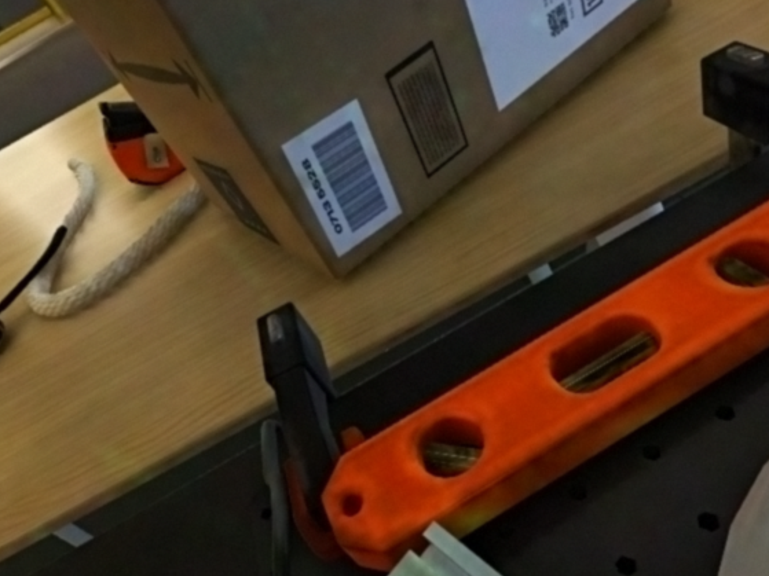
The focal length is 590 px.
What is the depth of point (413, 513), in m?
0.169
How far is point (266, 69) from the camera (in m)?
0.292
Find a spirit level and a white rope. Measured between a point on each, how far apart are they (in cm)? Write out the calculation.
Spirit level: pixel (706, 330), depth ≈ 17.8 cm
White rope: pixel (172, 223), depth ≈ 51.2 cm
Offset across the image ≈ 30.6 cm
Depth offset = 51.2 − 17.8 = 33.4 cm
Total distance = √(offset across the image² + depth offset²) = √(30.6² + 33.4²) = 45.3 cm
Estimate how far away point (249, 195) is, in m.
0.383
